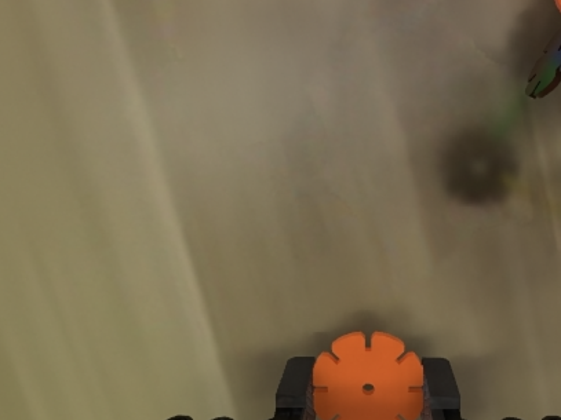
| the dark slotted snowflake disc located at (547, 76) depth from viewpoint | 10 centimetres. |
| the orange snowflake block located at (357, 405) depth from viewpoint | 12 centimetres. |
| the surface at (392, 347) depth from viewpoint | 12 centimetres. |
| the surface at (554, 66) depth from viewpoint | 10 centimetres. |
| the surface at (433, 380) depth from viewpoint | 11 centimetres. |
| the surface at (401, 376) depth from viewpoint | 12 centimetres. |
